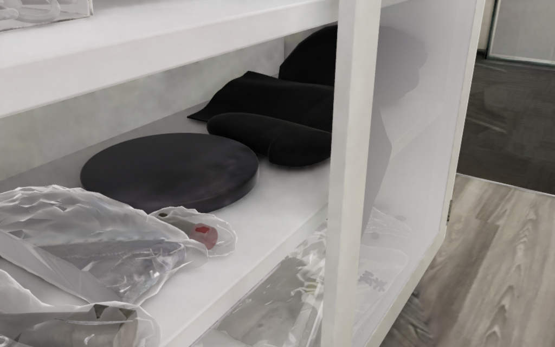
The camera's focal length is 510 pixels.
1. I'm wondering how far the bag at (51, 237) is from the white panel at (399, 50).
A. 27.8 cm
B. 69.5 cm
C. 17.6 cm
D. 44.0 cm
D.
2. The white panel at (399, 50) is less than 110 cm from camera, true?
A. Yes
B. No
A.
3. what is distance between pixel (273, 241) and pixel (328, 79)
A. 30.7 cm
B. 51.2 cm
B.
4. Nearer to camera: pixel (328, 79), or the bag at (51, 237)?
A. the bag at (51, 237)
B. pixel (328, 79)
A.
